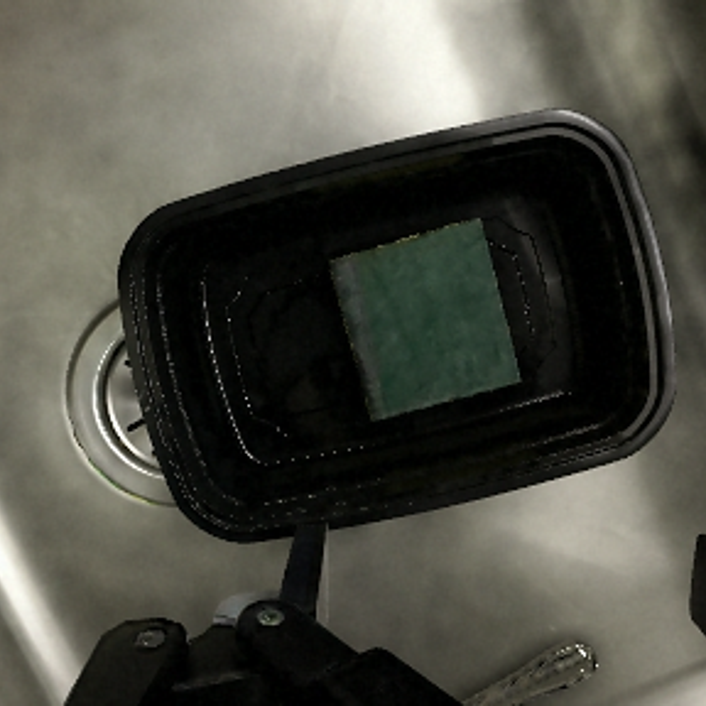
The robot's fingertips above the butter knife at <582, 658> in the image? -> yes
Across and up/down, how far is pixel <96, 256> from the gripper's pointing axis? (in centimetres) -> left: 16.9 centimetres and up: 7.4 centimetres
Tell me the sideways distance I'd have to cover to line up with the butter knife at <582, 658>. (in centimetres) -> right: 7.7 centimetres
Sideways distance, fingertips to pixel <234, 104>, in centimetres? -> left: 9.8 centimetres
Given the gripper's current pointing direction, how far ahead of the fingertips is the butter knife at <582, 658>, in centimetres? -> 14.3 centimetres
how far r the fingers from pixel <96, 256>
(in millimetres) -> 245 millimetres
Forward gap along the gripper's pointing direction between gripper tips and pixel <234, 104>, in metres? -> 0.165 metres
